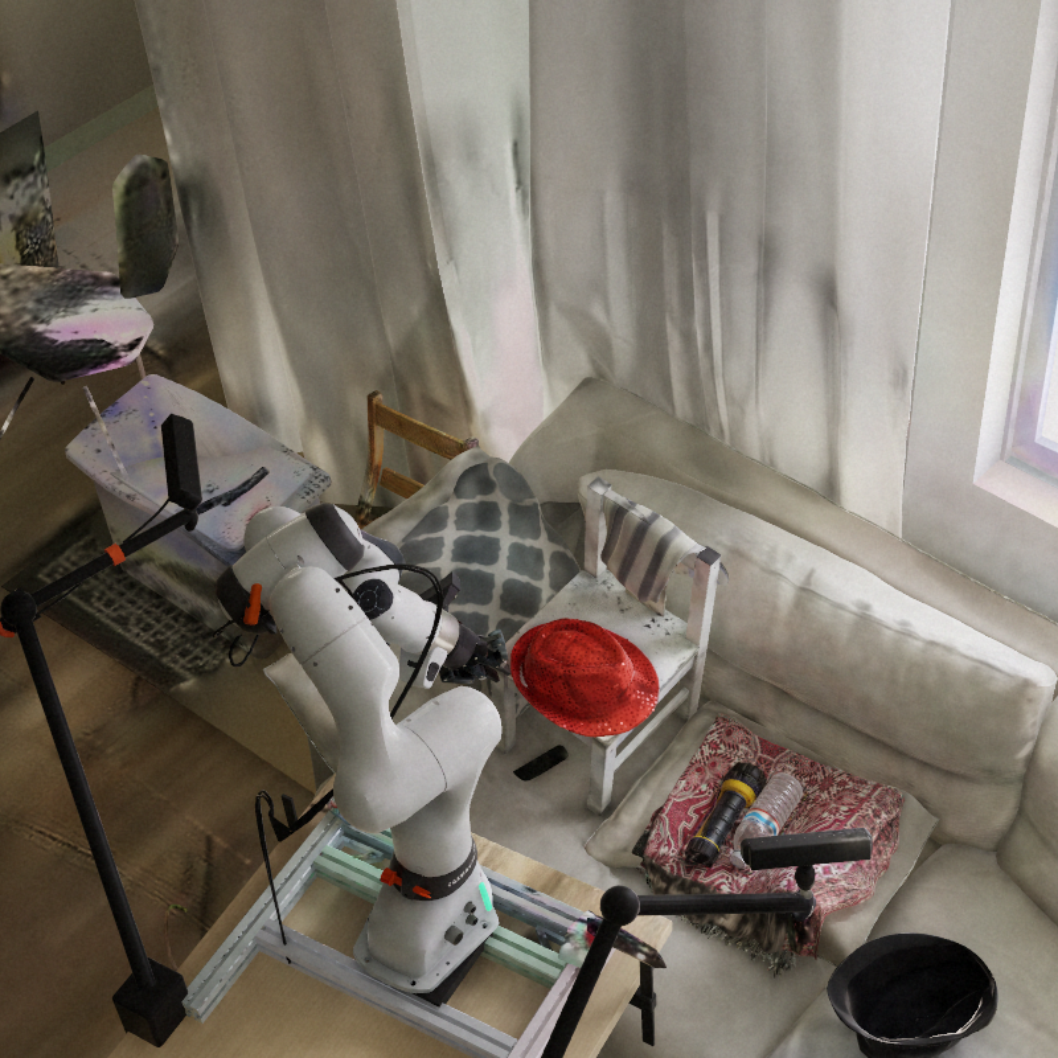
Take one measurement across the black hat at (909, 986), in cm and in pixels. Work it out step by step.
Actual size ≈ 19.6 cm
Edge pixels: (880, 937), (947, 1050)
Size in pixels = √((947 − 880)² + (1050 − 937)²) = 131 px
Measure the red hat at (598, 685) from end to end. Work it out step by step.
Actual size ≈ 26.8 cm
Edge pixels: (515, 644), (651, 712)
Size in pixels = √((651 − 515)² + (712 − 644)²) = 152 px
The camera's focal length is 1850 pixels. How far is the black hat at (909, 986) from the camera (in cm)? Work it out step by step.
Depth = focal length × actual size / size in pixels = 1850 × 19.6 / 131 = 276.8 cm
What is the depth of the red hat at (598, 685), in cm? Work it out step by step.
Depth = focal length × actual size / size in pixels = 1850 × 26.8 / 152 = 326.2 cm
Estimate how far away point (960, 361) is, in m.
3.045
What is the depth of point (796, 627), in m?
3.197
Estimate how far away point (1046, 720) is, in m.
3.026
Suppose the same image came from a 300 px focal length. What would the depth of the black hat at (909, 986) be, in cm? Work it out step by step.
Depth = focal length × actual size / size in pixels = 300 × 19.6 / 131 = 44.9 cm
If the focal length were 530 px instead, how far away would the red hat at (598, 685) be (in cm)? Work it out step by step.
Depth = focal length × actual size / size in pixels = 530 × 26.8 / 152 = 93.4 cm
